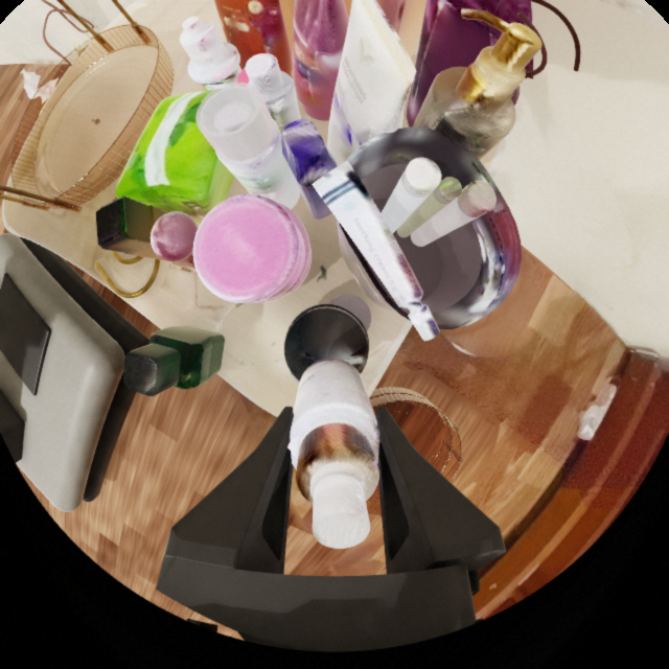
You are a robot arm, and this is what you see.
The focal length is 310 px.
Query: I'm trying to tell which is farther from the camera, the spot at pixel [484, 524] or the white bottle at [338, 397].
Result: white bottle at [338, 397]
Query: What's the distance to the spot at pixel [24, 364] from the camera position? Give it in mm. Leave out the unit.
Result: 375
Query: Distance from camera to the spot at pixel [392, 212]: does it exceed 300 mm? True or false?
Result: False
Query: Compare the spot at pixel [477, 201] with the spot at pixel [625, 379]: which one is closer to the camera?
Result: spot at pixel [477, 201]
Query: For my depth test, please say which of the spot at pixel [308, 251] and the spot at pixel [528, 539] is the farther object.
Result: spot at pixel [528, 539]
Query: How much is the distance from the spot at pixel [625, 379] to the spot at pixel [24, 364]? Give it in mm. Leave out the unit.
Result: 1261
